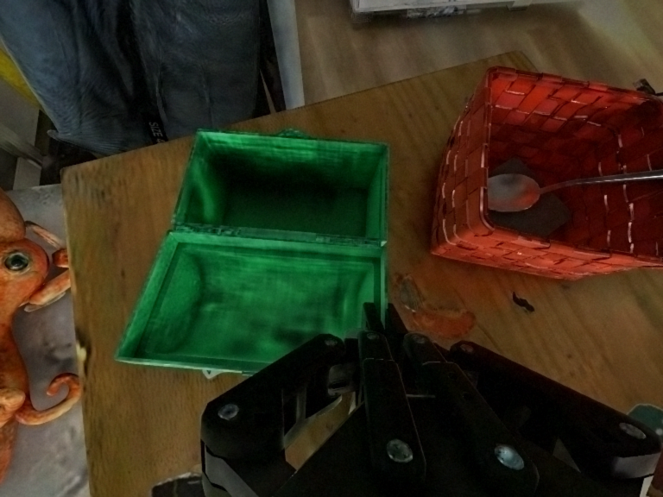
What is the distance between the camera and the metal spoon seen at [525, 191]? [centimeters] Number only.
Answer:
22.9
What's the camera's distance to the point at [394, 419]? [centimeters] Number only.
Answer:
7.3
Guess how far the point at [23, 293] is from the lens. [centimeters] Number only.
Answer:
62.1
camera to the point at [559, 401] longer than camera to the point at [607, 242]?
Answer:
No
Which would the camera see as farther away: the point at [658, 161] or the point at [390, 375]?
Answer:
point at [658, 161]
